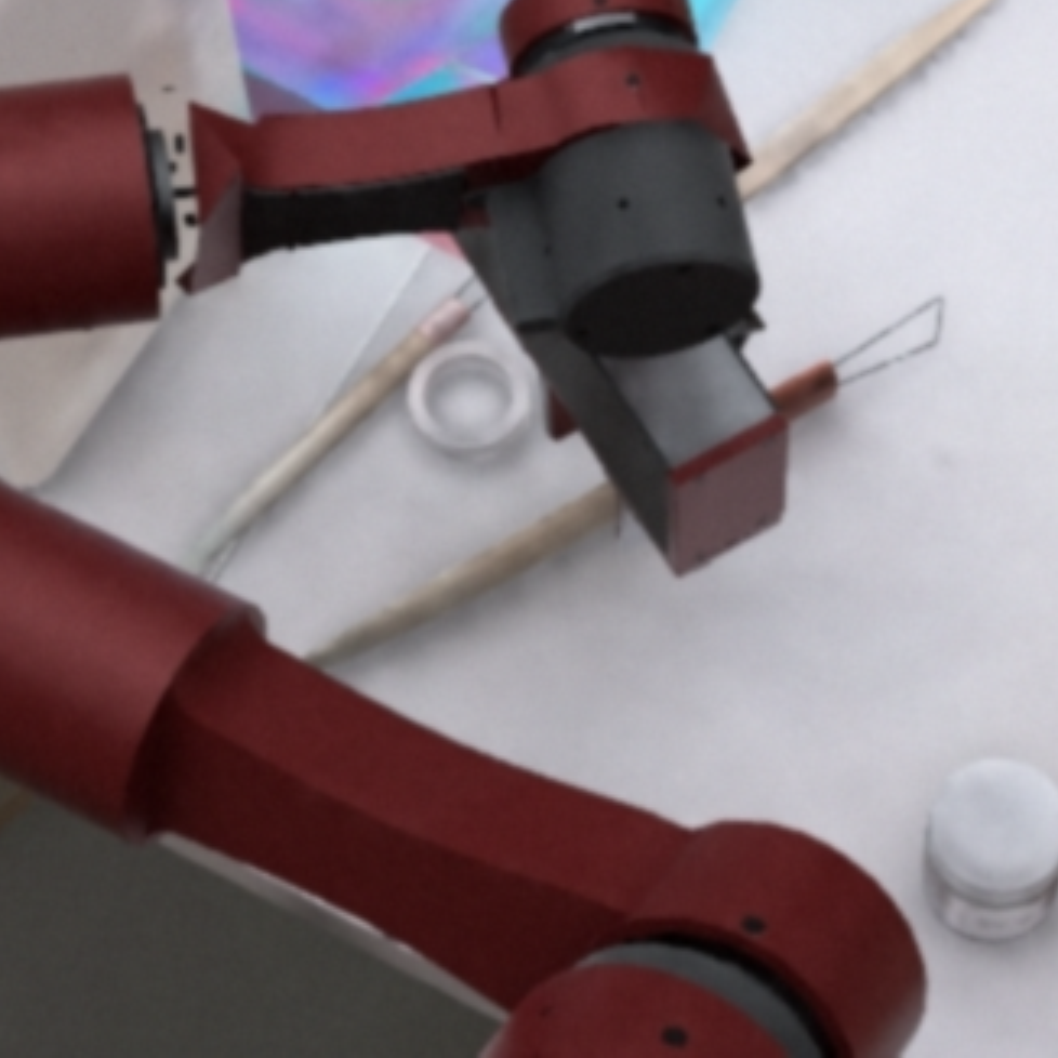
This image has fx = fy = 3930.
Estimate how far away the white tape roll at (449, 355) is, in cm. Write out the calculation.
True size: about 4.7 cm
Opposite edges: (468, 341), (468, 464)
Apparent size = 464 - 341 = 123 px
Distance from the camera = focal length * true size / apparent size = 3930 * 4.7 / 123 = 150.2 cm
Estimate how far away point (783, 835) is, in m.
1.03
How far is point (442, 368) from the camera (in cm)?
147.3
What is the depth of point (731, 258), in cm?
110.4
